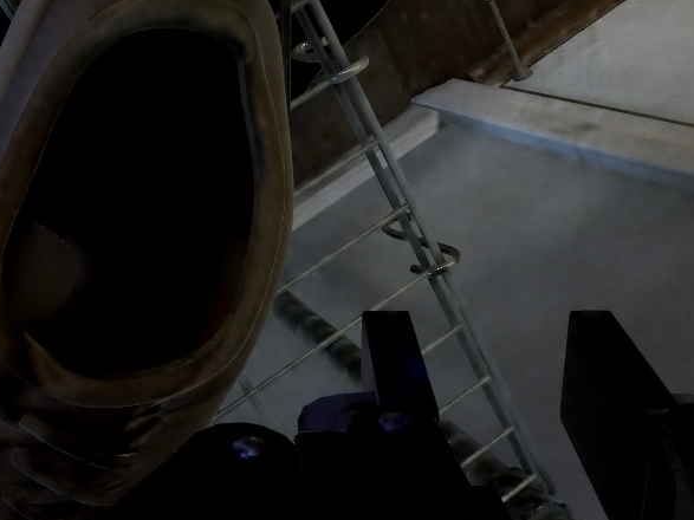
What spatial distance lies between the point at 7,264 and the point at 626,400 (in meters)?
0.204

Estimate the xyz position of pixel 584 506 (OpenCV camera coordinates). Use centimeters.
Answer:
(12.1, 12.6, 50.9)

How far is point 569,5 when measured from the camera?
107.6 cm

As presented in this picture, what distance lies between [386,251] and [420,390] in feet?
2.257

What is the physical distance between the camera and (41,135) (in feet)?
0.817

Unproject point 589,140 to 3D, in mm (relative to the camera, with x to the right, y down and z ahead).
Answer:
(191, -95, 789)

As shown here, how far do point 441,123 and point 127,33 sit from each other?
0.767 meters

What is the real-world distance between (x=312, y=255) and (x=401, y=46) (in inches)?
10.57

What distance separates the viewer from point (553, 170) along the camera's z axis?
2.654 ft

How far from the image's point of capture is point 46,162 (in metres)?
0.287

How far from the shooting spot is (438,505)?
0.334ft

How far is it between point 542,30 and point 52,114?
88.8 centimetres

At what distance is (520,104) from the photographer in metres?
0.915

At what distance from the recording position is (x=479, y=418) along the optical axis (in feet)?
1.972

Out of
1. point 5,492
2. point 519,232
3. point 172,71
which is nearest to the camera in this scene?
point 5,492

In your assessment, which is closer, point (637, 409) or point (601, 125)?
point (637, 409)

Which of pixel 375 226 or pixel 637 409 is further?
pixel 375 226

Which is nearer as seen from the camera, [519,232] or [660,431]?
[660,431]

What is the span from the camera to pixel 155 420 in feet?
0.885

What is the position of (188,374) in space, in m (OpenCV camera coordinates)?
(-0.042, 0.030, 0.264)

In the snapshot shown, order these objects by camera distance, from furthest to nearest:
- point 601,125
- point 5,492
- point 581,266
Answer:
point 601,125, point 581,266, point 5,492

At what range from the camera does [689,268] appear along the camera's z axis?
625 mm

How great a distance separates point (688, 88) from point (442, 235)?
242 millimetres
